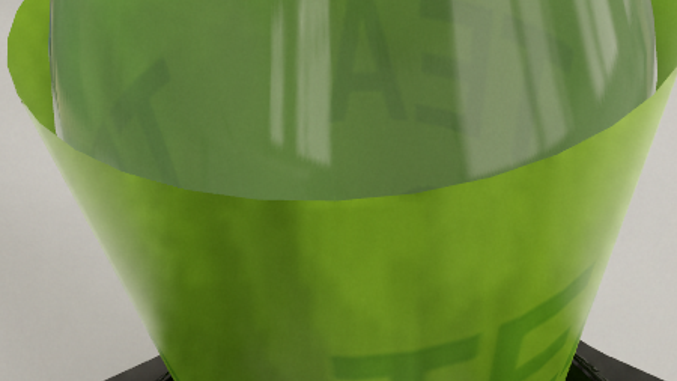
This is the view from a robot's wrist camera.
- farthest of point [218, 220] and point [2, 291]: Point [2, 291].
- closest between point [428, 229] and point [614, 279]: Point [428, 229].
- Distance (point [2, 291], point [218, 220]): 26.9 cm.
- Distance (point [176, 339], point [45, 2]): 3.9 cm.
